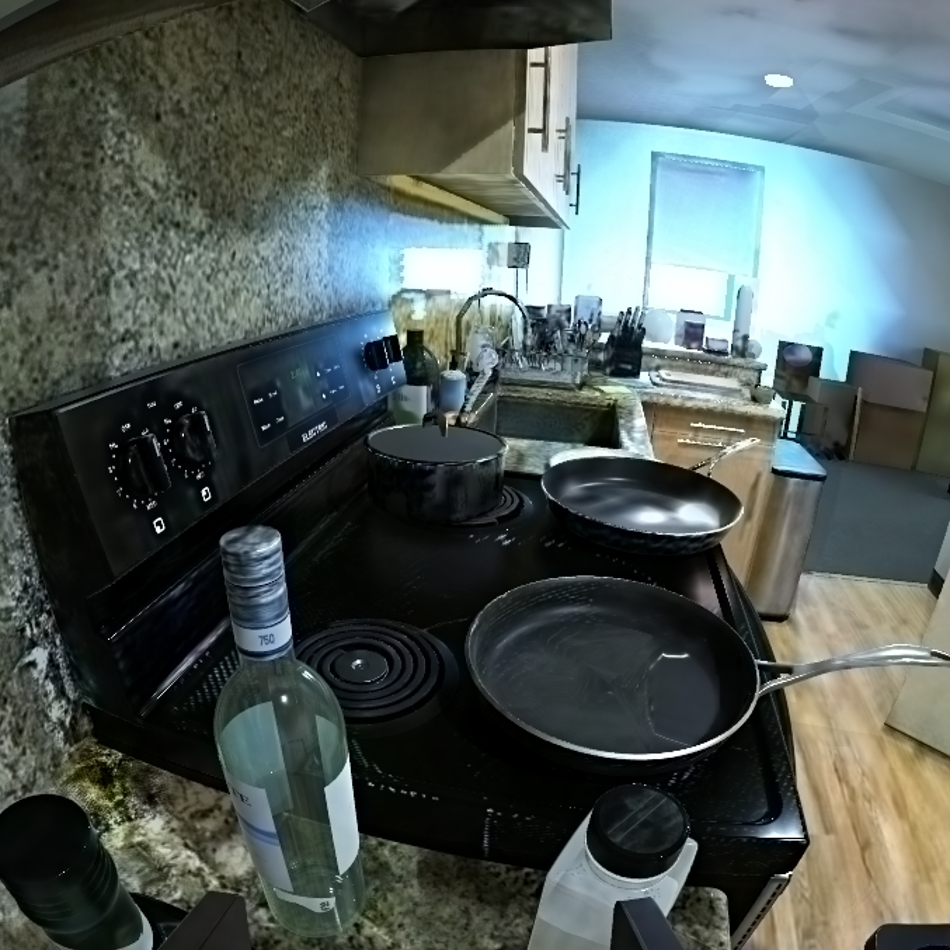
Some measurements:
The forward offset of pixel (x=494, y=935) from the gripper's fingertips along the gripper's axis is 309 mm.
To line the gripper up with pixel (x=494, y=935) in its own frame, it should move 31 mm right and 195 mm down.
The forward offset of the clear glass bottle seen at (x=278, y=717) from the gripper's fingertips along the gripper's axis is 199 mm.
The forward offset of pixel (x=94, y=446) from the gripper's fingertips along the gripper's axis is 307 mm.
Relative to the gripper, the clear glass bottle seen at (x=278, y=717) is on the left.
